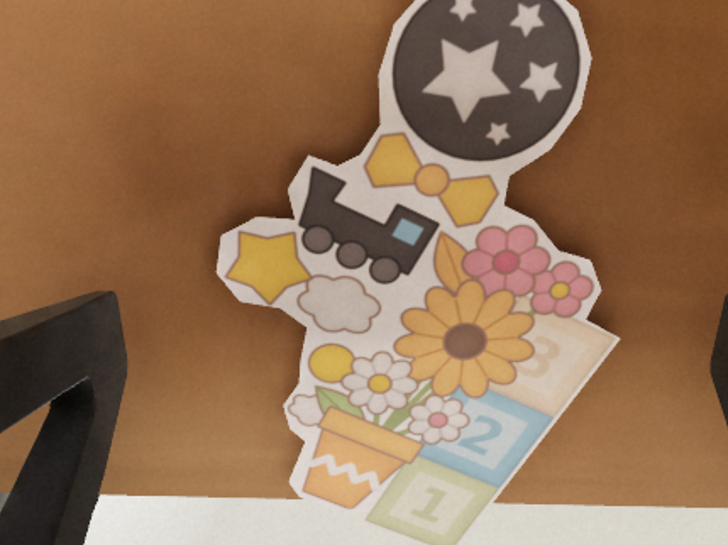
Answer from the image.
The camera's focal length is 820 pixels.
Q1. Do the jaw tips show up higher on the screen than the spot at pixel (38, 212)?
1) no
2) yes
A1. 1

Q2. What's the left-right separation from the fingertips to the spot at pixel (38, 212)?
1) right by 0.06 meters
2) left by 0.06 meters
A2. 2

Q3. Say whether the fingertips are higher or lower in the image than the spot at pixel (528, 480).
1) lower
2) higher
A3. 2

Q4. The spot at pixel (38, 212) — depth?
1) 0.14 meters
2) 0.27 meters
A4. 1

